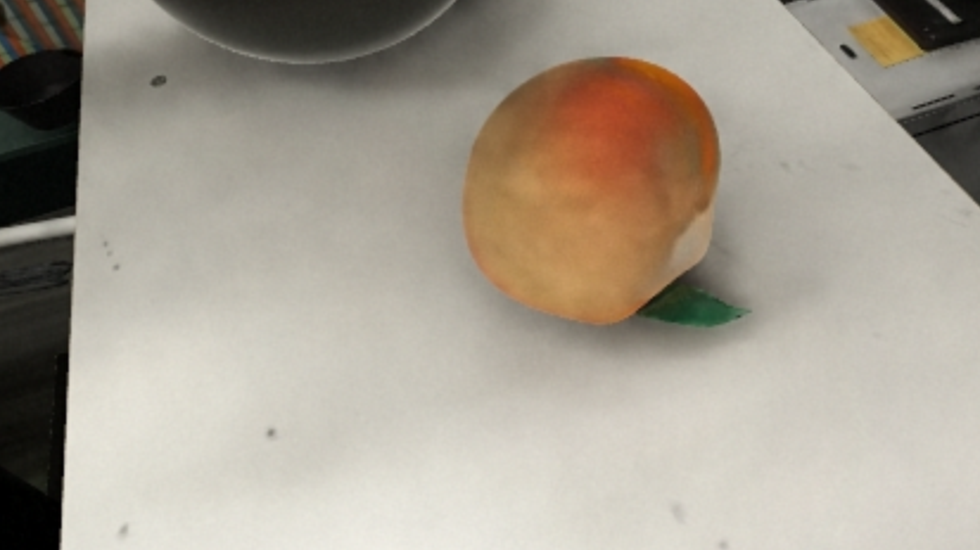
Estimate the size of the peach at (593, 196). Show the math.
Real size ≈ 7.2 cm
Endpoints: (568, 61), (617, 322)
Apparent size = sqrt((617 - 568)^2 + (322 - 61)^2) = 266 px
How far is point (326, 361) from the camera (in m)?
0.242
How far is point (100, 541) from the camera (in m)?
0.213
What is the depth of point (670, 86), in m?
0.203
